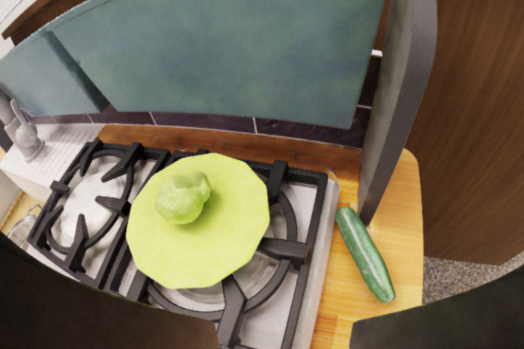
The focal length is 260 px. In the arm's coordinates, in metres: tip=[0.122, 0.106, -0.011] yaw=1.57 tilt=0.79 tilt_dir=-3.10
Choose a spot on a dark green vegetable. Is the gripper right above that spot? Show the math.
Dark green vegetable: at (355, 244)
Going straight down, the gripper lands at: (289, 340)
Error right in the image ~ 0.043 m
Error up in the image ~ 0.060 m
Image right, in the arm's axes = (cos(yaw), sin(yaw)) = (cos(1.57), sin(1.57)) = (0.001, 1.000)
Image up, in the arm's axes = (-sin(yaw), cos(yaw)) = (-1.000, 0.001)
Move = error right * image right + error up * image up = 0.043 * (0.001, 1.000) + 0.060 * (-1.000, 0.001) = (-0.060, 0.043) m
Goal = tip + move = (0.122, 0.106) + (-0.060, 0.043) = (0.062, 0.149) m
Distance to move = sqrt((-0.060)**2 + 0.043**2) = 0.074 m
Lined up (within 0.02 m)? 0.074 >= 0.02, so no
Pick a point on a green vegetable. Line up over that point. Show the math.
Green vegetable: at (177, 200)
Going straight down, the gripper lands at: (289, 340)
Error right in the image ~ -0.060 m
Error up in the image ~ 0.067 m
Image right, in the arm's axes = (cos(yaw), sin(yaw)) = (cos(1.57), sin(1.57)) = (0.001, 1.000)
Image up, in the arm's axes = (-sin(yaw), cos(yaw)) = (-1.000, 0.001)
Move = error right * image right + error up * image up = -0.060 * (0.001, 1.000) + 0.067 * (-1.000, 0.001) = (-0.067, -0.060) m
Goal = tip + move = (0.122, 0.106) + (-0.067, -0.060) = (0.055, 0.046) m
Distance to move = sqrt((-0.067)**2 + (-0.060)**2) = 0.090 m
Lined up to begin with (within 0.02 m)? 0.090 >= 0.02, so no
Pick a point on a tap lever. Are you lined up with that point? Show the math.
Tap lever: at (28, 135)
Going straight down, the gripper lands at: (289, 340)
Error right in the image ~ -0.373 m
Error up in the image ~ 0.196 m
Image right, in the arm's axes = (cos(yaw), sin(yaw)) = (cos(1.57), sin(1.57)) = (0.001, 1.000)
Image up, in the arm's axes = (-sin(yaw), cos(yaw)) = (-1.000, 0.001)
Move = error right * image right + error up * image up = -0.373 * (0.001, 1.000) + 0.196 * (-1.000, 0.001) = (-0.196, -0.373) m
Goal = tip + move = (0.122, 0.106) + (-0.196, -0.373) = (-0.074, -0.267) m
Distance to move = sqrt((-0.196)**2 + (-0.373)**2) = 0.421 m
Lined up (within 0.02 m)? 0.421 >= 0.02, so no
